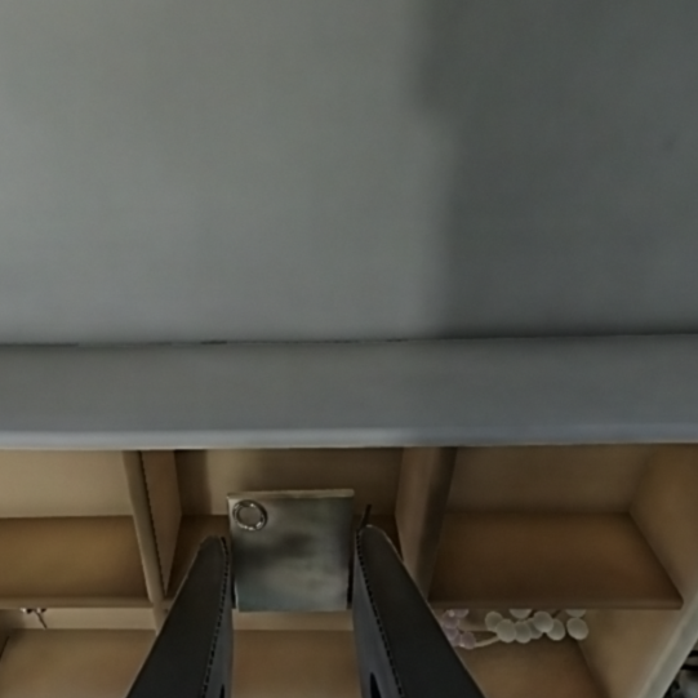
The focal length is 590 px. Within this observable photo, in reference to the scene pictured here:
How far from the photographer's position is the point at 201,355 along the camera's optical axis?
0.098 metres

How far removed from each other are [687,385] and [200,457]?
0.268 feet

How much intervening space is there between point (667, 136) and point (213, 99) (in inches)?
2.56

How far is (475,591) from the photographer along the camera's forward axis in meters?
0.115

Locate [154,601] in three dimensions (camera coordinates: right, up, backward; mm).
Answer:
(-38, -46, -106)

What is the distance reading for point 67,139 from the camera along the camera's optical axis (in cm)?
7.9

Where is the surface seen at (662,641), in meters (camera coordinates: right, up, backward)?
(0.055, -0.053, -0.125)

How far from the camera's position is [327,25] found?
0.076 meters

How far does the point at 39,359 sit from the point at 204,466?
0.038m

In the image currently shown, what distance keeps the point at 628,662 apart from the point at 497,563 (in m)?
0.040

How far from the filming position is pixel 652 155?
9.3 cm

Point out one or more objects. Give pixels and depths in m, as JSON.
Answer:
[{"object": "rectangle pendant", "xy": [306, 576], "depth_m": 0.100}]

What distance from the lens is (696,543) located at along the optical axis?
4.47 inches

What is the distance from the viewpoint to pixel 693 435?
9.1cm

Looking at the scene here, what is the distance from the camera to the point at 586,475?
126 millimetres
